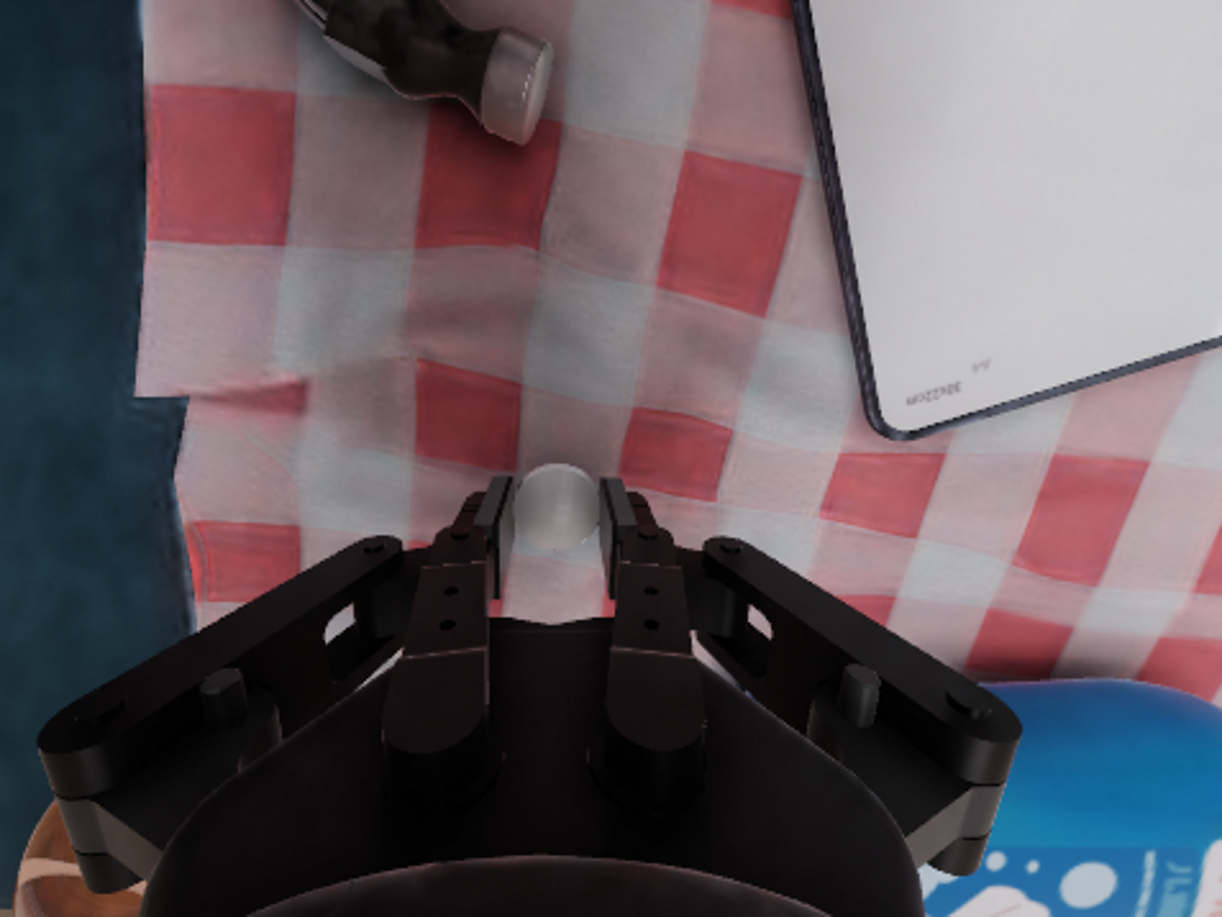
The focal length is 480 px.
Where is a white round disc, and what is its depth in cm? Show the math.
Location: (559, 495)
Endpoints: (555, 463), (555, 550)
Size in the image = 550 - 463 = 87 px
True size: about 3.0 cm
Distance = focal length * true size / size in the image = 480 * 3.0 / 87 = 16.6 cm
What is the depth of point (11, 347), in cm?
16.6
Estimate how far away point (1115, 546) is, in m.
0.199
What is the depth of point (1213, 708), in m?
0.182
